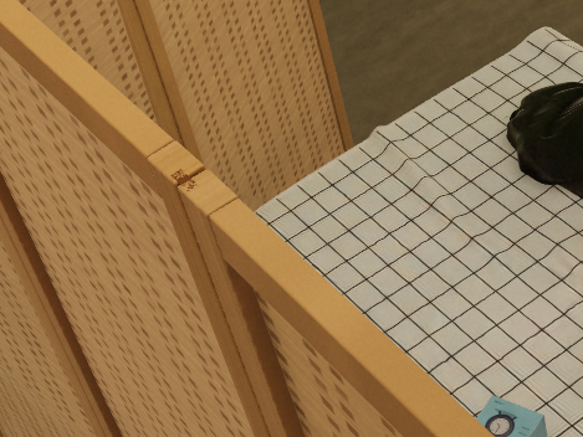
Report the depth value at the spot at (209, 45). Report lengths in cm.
241 cm.
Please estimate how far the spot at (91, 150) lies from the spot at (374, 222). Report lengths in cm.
120 cm.
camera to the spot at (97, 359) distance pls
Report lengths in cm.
143 cm.
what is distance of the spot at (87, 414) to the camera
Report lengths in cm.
161 cm.
